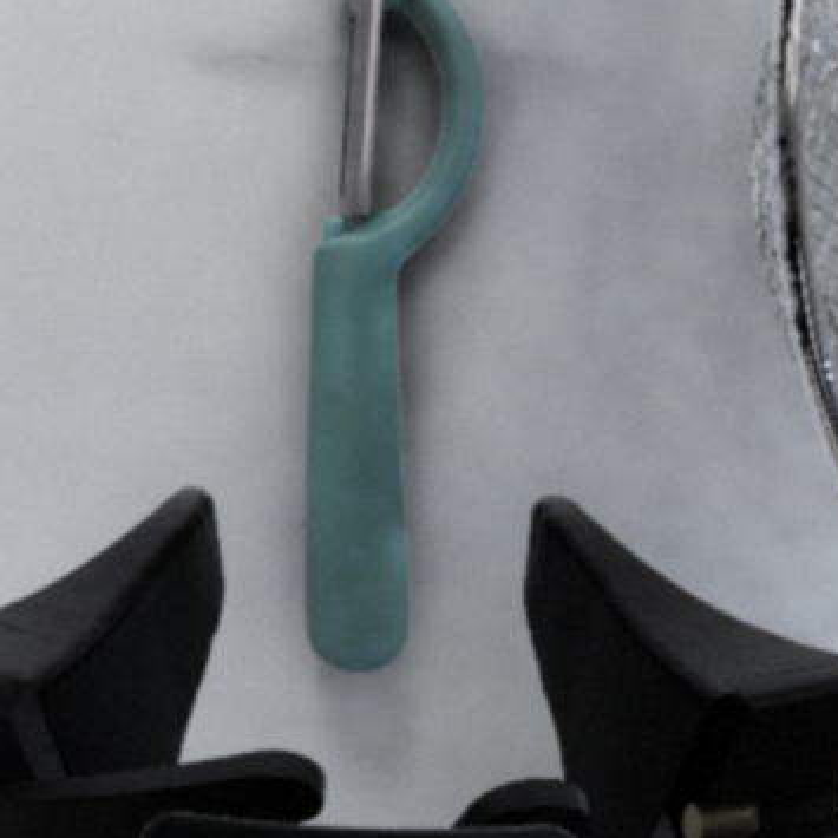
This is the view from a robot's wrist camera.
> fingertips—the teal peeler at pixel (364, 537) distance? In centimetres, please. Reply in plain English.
It's 2.4cm.
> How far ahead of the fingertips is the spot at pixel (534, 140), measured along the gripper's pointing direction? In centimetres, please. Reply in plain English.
Looks like 6.1cm.
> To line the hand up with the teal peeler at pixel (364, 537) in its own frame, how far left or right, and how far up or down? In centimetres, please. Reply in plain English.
Move 0.2cm to the left and 1.3cm down.
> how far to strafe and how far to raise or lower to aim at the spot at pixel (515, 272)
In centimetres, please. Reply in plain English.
You'd go 3.2cm to the right and 3.5cm up.
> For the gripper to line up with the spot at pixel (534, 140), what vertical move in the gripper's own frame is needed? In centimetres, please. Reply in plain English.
Target offset 6.5cm up.
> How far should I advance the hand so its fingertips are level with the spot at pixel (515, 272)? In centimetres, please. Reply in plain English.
5.5cm ahead.
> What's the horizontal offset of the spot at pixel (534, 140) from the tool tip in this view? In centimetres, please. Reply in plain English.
3.6cm to the right or so.
